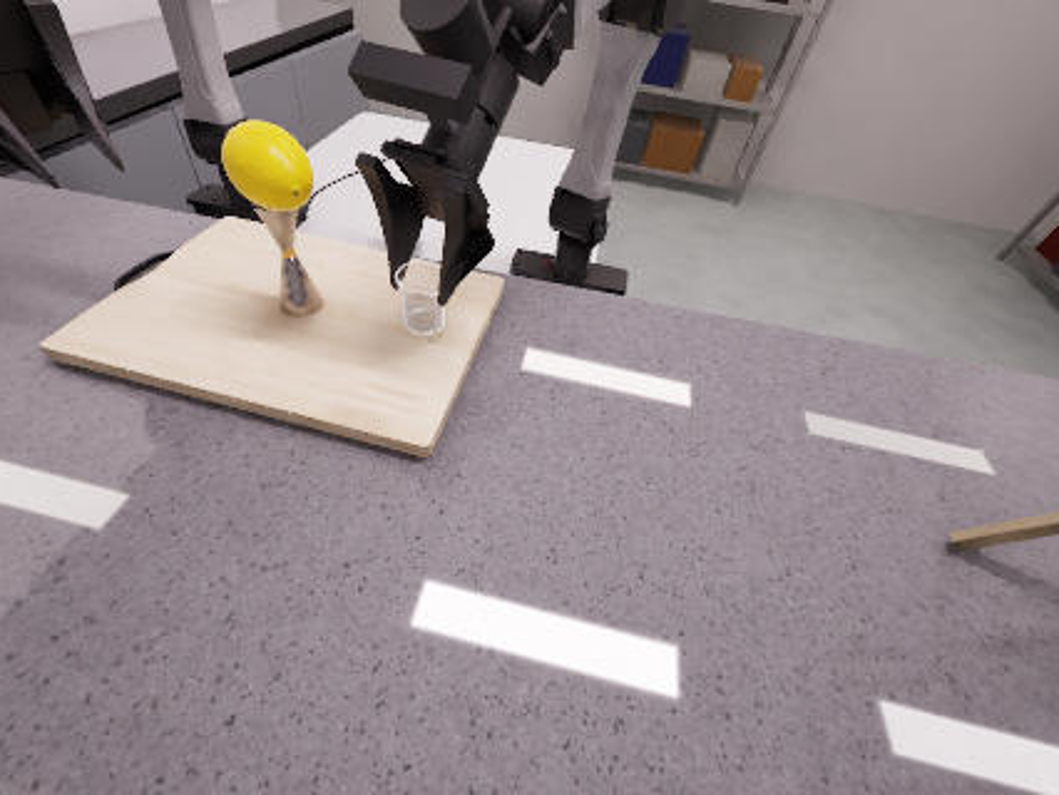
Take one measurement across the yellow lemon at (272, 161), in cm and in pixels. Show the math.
Actual size ≈ 6.3 cm
Opposite edges: (241, 193), (295, 139)
Size in the image = √((295 − 241)² + (193 − 139)²) = 76 px
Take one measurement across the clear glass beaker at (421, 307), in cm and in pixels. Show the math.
Actual size ≈ 7.3 cm
Opposite edges: (416, 260), (424, 334)
Size in the image = √((424 − 416)² + (334 − 260)²) = 74 px
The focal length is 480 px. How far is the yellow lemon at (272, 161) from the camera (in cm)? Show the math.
Depth = focal length × actual size / size in the image = 480 × 6.3 / 76 = 39.8 cm
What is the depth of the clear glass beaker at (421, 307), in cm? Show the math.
Depth = focal length × actual size / size in the image = 480 × 7.3 / 74 = 47.4 cm
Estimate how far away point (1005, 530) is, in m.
0.38
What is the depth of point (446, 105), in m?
0.33
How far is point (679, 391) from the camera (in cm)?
51.0
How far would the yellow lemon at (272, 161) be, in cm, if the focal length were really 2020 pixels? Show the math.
Depth = focal length × actual size / size in the image = 2020 × 6.3 / 76 = 167.4 cm
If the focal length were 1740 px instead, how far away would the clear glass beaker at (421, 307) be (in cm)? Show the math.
Depth = focal length × actual size / size in the image = 1740 × 7.3 / 74 = 171.6 cm
